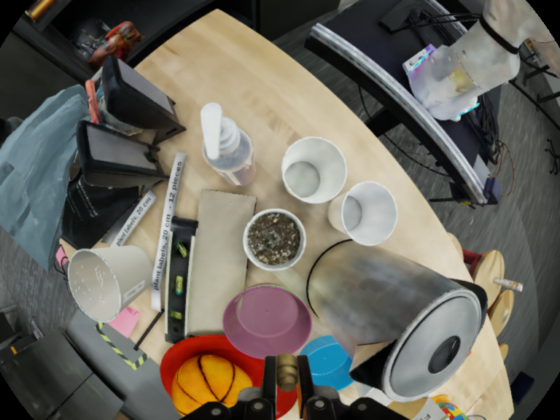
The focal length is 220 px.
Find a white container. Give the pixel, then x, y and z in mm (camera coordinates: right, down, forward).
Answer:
(100, 281), at (-280, 112, 257)

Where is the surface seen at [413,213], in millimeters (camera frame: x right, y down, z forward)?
(243, 6, 357)

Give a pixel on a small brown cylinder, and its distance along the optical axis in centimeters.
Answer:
(288,374), 9.9 centimeters

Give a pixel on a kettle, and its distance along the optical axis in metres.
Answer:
(378,289), 0.182 metres

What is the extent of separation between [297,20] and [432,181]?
158.3cm

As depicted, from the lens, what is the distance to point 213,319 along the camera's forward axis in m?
0.315

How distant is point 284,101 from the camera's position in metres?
0.339

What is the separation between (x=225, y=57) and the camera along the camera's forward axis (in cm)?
33.1

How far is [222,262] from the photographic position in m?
0.315

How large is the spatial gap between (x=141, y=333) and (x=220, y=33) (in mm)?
589

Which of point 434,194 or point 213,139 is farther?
point 434,194

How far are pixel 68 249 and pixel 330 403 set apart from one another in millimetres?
499

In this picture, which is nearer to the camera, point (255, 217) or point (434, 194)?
point (255, 217)

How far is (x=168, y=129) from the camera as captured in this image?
29.0 centimetres

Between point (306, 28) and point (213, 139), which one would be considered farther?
point (306, 28)

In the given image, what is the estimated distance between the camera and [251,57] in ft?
1.098

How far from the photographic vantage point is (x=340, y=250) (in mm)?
308

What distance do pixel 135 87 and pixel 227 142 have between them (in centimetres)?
14.8

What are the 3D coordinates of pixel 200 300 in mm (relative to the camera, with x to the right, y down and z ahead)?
(-125, 142, 313)

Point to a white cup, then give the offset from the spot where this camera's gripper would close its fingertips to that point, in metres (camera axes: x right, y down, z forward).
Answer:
(366, 210), offset (0.129, -0.097, 0.209)

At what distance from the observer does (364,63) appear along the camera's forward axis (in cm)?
35.4
